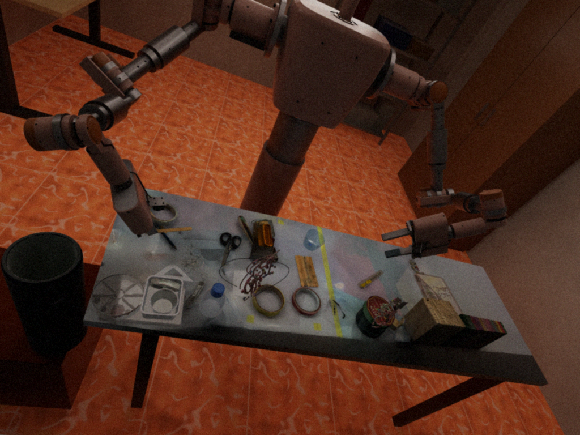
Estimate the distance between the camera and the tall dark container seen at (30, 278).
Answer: That's 791 millimetres.
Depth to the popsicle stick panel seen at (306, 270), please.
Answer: 993 millimetres from the camera.
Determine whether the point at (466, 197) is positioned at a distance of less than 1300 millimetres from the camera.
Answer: Yep.
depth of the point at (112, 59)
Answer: Around 795 millimetres.
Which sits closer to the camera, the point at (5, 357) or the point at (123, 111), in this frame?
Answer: Should be the point at (123, 111).
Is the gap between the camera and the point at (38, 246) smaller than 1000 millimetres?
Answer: Yep.
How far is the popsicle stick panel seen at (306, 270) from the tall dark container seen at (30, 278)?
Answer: Approximately 714 millimetres.
